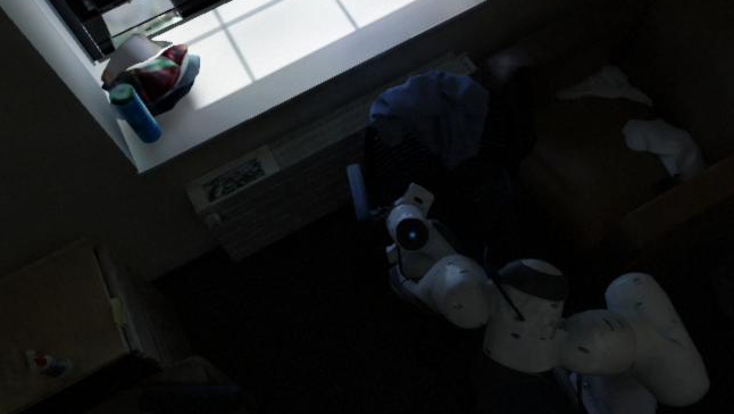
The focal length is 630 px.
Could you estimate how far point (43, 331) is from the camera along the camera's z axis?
1.75m

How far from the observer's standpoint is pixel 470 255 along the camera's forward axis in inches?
80.24

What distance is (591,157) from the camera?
2148 mm

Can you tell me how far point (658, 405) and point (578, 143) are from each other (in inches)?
38.57

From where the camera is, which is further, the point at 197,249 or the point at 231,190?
the point at 197,249

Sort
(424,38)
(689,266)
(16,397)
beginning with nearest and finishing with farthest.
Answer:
(16,397) < (424,38) < (689,266)

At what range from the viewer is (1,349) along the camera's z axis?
1.74m

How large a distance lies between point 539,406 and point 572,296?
93.2 centimetres

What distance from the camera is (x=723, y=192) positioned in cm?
180.8

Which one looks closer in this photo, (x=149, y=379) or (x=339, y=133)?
(x=149, y=379)

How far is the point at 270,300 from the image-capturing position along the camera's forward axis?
249.2 centimetres

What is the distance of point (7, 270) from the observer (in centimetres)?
197.7

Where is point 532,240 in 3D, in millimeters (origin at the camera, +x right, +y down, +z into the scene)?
(654, 133, 2512)

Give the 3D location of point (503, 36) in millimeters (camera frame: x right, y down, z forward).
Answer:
(502, -624, 2335)

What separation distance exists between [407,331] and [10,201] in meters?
1.42

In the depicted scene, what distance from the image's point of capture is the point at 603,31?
2.09 metres

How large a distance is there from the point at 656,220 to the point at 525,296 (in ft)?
3.20
